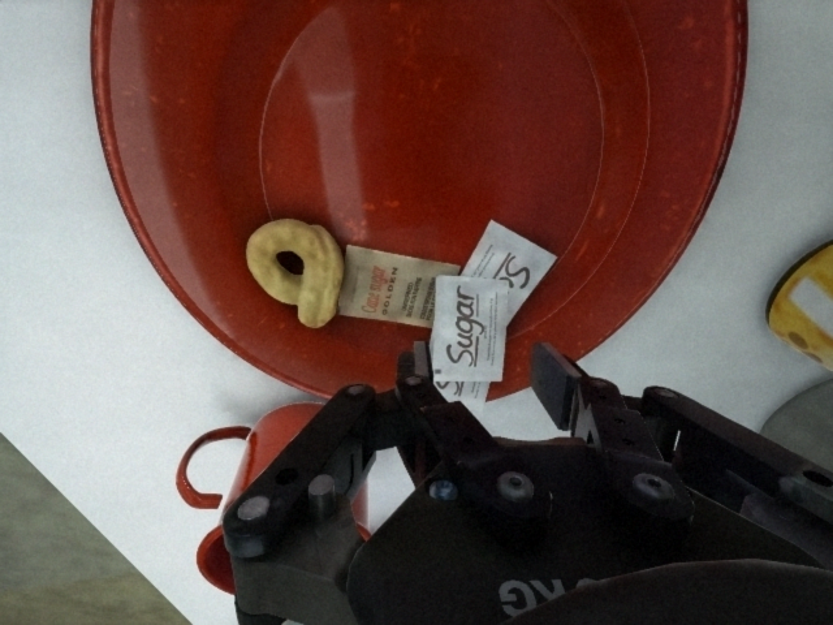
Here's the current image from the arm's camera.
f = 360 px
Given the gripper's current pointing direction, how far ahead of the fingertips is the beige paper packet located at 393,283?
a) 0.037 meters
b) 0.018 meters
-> a) 0.037 meters
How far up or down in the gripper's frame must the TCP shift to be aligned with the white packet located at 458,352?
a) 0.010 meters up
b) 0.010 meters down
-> b) 0.010 meters down
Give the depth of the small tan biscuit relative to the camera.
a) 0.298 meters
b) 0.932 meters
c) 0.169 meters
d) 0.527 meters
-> c) 0.169 meters
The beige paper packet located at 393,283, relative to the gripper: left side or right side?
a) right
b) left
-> b) left
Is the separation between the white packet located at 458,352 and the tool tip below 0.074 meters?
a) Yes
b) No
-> a) Yes
